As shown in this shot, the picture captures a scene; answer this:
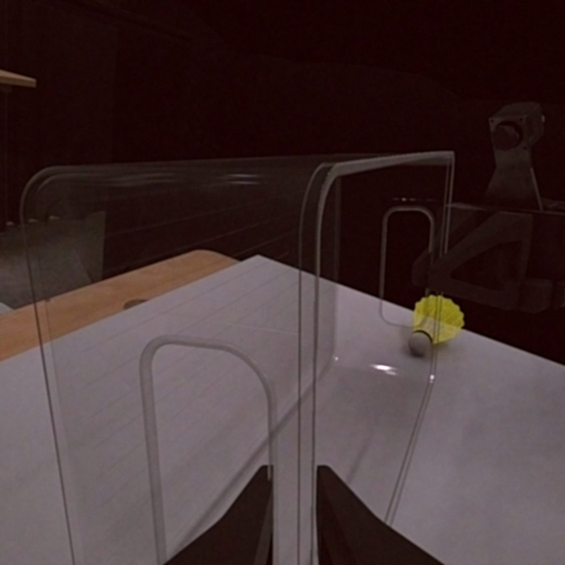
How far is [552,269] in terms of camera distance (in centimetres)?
34.2

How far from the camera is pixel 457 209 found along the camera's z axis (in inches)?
14.17

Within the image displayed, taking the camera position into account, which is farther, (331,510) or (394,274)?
(394,274)

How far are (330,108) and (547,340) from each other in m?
1.044

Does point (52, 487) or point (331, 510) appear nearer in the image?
point (331, 510)

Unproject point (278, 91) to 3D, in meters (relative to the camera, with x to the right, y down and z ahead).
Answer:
(-0.015, -0.676, 1.719)

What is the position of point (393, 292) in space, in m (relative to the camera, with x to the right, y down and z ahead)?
(0.381, 0.033, 1.674)

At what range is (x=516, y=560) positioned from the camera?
1.035ft

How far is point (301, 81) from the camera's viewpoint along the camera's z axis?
1680 mm

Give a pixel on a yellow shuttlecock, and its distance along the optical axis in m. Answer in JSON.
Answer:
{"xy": [445, 337], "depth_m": 0.586}

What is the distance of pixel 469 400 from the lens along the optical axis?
0.495 m

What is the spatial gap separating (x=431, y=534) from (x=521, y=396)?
26.6cm

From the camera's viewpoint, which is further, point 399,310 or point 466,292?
point 399,310

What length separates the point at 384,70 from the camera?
155.6cm

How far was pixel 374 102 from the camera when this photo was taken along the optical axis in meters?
1.589

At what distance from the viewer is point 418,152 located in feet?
5.092

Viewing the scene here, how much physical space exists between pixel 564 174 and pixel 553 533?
51.88 inches

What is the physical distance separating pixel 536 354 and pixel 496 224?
4.768 feet
